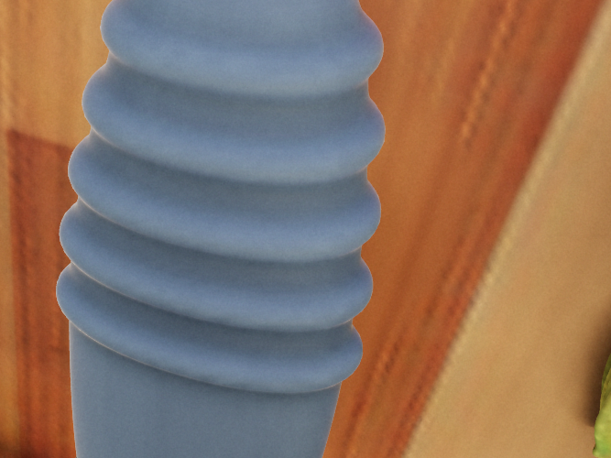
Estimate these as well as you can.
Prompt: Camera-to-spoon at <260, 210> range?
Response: 5.3 cm

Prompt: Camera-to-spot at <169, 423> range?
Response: 6.2 cm

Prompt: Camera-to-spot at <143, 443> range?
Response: 6.4 cm

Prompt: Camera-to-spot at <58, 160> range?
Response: 15.5 cm

